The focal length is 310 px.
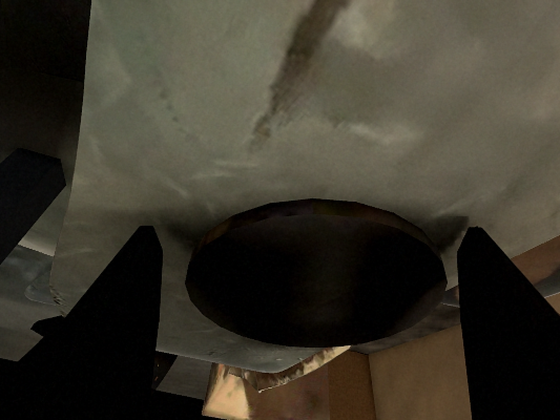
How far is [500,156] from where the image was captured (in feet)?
0.228

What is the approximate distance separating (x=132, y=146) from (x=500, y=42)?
0.079 m

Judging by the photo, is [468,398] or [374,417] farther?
[374,417]

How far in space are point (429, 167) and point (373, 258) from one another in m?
0.031

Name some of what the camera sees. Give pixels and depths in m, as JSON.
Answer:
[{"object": "black disc", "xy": [360, 276], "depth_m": 0.096}]

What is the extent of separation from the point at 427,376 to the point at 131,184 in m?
0.659

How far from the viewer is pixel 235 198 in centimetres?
8.5

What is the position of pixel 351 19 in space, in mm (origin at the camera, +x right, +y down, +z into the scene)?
(13, -34, 55)

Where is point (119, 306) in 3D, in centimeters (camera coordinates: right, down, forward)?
(-3.6, 2.2, 7.3)

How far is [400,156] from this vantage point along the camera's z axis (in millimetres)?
71

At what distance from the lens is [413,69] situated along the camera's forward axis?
59 mm

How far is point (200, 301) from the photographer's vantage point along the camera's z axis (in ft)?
0.380

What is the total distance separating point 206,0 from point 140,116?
0.090ft

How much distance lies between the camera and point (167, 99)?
2.60 inches

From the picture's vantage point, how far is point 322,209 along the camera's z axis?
80 mm

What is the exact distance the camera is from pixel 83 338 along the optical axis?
6.3cm

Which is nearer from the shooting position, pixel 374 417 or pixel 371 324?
pixel 371 324

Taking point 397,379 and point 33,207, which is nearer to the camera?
point 33,207
